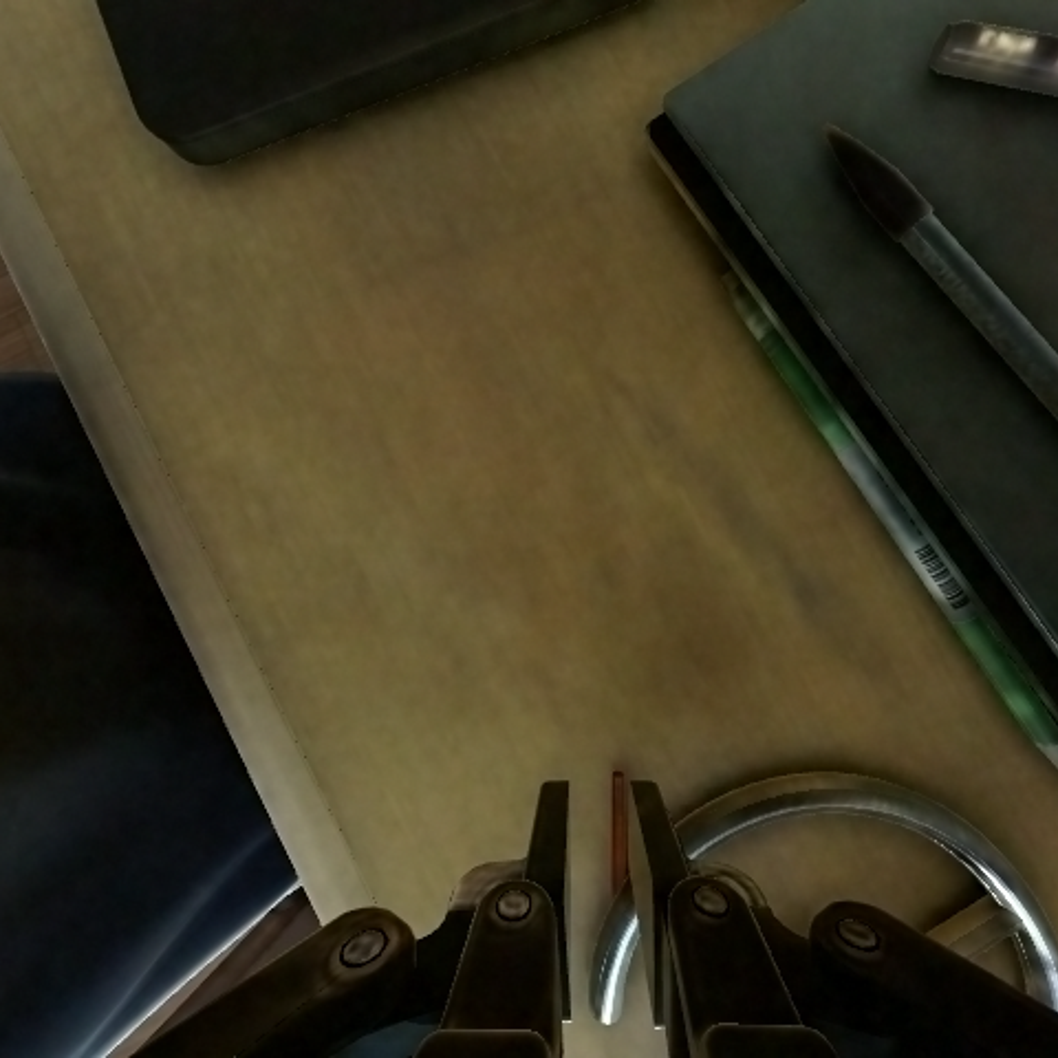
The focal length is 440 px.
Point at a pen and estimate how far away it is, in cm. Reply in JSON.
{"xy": [913, 214], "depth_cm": 11.0}
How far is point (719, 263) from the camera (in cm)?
13.9
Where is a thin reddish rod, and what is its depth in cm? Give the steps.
Location: (616, 794)
Edges: (617, 771), (617, 892)
Size in the image = 892 − 771 = 121 px
Real size ≈ 3.4 cm
Depth = focal length × real size / size in the image = 440 × 3.4 / 121 = 12.4 cm
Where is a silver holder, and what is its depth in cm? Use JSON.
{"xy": [790, 792], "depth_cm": 12.3}
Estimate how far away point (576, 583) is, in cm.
13.5
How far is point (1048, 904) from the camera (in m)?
0.13
